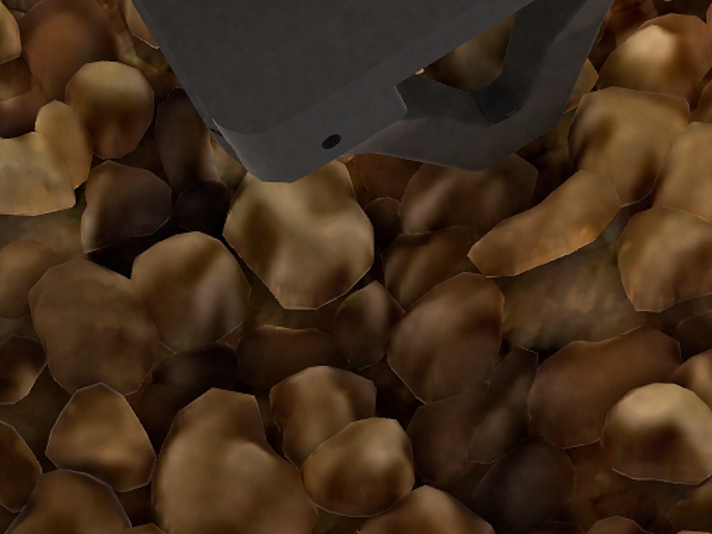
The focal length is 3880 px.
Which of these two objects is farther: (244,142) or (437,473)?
(437,473)

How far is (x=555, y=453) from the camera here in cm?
51.6

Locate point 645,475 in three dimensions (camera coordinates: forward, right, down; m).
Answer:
(0.505, 0.038, 0.027)

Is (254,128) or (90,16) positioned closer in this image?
(254,128)

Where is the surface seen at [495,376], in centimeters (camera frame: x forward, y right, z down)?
(52.4, 1.9, 1.5)

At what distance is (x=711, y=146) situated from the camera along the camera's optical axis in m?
0.517

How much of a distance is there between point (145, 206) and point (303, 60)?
0.401 feet

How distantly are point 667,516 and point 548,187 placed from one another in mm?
53

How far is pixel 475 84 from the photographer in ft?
1.752

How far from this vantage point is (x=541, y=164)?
53.7 cm

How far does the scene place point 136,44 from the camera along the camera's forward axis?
56.1 cm

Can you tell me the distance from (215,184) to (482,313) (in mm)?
48

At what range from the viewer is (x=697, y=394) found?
508 millimetres

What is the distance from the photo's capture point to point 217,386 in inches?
21.26

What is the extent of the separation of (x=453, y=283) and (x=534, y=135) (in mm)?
23

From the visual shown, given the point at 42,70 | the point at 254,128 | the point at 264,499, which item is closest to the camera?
the point at 254,128

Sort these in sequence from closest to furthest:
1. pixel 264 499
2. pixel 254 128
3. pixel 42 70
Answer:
pixel 254 128 → pixel 264 499 → pixel 42 70

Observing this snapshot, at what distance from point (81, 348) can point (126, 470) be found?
1.9 cm

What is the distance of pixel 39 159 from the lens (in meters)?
0.542

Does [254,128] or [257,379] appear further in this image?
[257,379]

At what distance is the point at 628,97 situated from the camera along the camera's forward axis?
1.717 ft

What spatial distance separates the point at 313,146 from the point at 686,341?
0.100m

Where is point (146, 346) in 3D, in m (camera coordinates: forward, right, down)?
(0.538, -0.029, 0.011)
